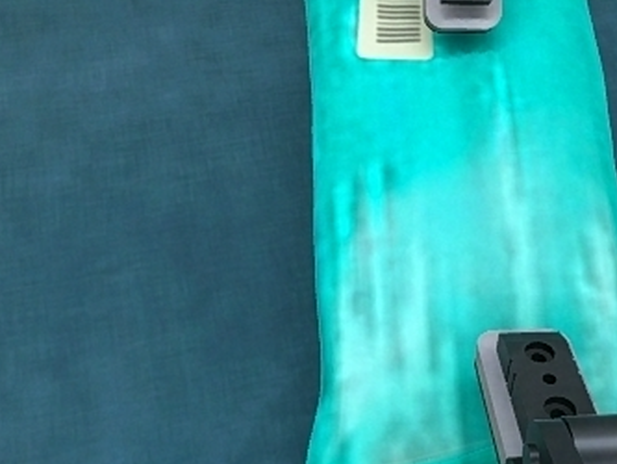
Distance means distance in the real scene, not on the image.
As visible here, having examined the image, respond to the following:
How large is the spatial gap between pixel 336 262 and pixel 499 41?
0.277 feet

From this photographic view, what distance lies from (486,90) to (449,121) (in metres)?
0.02

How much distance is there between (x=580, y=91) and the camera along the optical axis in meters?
0.20

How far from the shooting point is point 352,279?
18.7cm

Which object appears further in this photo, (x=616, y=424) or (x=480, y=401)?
(x=480, y=401)

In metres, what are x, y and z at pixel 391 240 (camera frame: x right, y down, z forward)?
(0.022, 0.002, 0.190)

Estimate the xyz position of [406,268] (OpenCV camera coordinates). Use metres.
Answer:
(0.026, 0.009, 0.186)

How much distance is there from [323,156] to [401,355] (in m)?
0.06

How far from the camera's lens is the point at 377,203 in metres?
0.19

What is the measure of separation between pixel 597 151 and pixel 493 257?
4.7 centimetres

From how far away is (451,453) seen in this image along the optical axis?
172 millimetres

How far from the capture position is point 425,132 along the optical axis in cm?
20.0

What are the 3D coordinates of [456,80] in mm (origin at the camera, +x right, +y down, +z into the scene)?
(43, -44, 206)

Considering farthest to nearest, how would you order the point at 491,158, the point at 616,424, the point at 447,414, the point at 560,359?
the point at 491,158 > the point at 447,414 > the point at 560,359 > the point at 616,424

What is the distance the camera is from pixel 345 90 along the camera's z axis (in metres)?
0.21

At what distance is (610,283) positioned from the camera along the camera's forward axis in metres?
0.18

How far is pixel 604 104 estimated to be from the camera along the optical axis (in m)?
0.21

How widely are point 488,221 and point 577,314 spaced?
0.03 metres

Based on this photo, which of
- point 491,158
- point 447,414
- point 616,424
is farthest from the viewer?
point 491,158

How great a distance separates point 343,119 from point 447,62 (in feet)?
0.12

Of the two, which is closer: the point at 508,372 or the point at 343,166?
the point at 508,372

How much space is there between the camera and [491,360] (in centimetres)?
15.5

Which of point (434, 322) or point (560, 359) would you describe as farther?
point (434, 322)
